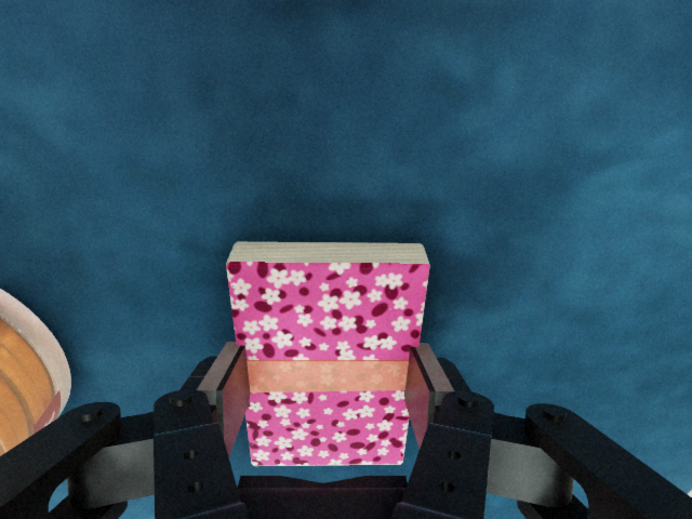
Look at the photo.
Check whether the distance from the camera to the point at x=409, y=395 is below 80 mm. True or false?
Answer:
false
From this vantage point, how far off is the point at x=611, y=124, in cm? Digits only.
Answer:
12.6
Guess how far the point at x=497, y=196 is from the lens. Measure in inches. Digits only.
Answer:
5.4
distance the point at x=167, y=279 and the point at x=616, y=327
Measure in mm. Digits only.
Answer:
157
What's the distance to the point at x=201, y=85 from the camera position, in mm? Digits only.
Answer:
119
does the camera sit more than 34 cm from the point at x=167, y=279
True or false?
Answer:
false
